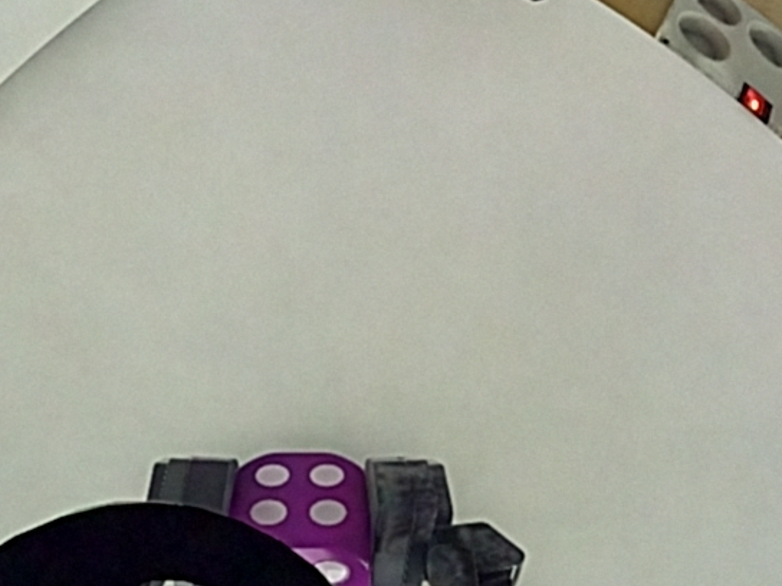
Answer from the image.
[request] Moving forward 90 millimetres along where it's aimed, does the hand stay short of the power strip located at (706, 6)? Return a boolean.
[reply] True
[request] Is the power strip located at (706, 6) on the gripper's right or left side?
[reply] right
